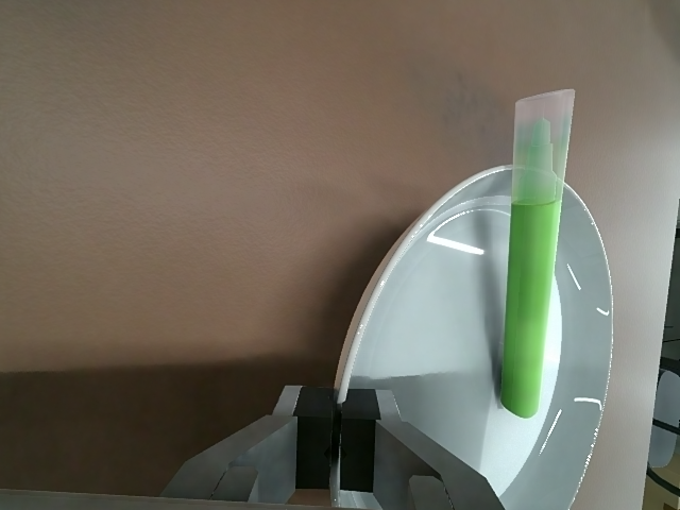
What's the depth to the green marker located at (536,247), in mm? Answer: Somewhere near 100 mm.
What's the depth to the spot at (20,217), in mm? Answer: Somewhere near 91 mm.
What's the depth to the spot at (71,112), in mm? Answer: Somewhere near 96 mm.
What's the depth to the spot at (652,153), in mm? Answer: Somewhere near 366 mm.
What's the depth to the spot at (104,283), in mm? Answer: Somewhere near 102 mm.
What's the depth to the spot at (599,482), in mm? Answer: Somewhere near 327 mm.
